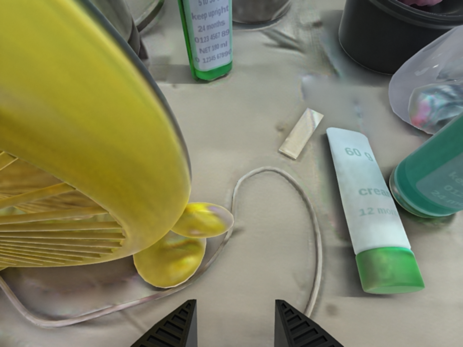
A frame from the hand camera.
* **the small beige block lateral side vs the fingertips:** right
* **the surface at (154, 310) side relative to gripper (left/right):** left
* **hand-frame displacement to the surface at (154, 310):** left: 0.054m, then down: 0.022m, then forward: 0.039m
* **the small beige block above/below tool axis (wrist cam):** up: 0.101m
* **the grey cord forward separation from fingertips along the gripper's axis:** 0.029m
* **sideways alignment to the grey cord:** left: 0.129m
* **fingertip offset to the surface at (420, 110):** right: 0.156m, then up: 0.117m, then forward: 0.098m
